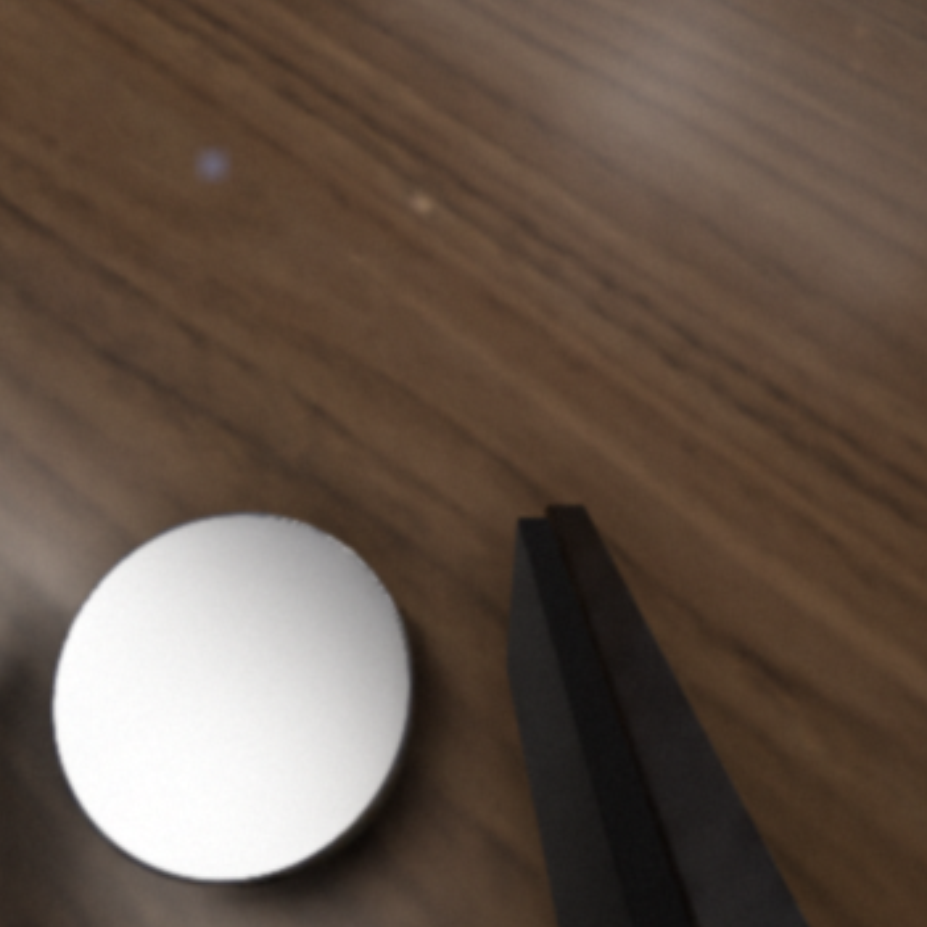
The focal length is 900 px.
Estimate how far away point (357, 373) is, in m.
0.123
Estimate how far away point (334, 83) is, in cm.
14.6
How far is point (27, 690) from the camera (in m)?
0.105
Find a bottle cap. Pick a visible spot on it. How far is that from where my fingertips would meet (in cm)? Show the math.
Where the fingertips would meet: pixel (233, 593), depth ≈ 9.3 cm
Bottle cap: pixel (275, 761), depth ≈ 8.9 cm
Forward = object depth - fingertip depth = 8.9 - 9.3 = -0.4 cm
Right of the fingertips ≈ 0.5 cm
Down from the fingertips ≈ 1.6 cm
Straight-line distance = sqrt(forward^2 + right^2 + down^2) = sqrt((-0.4)^2 + 0.5^2 + 1.6^2) = 1.7 cm
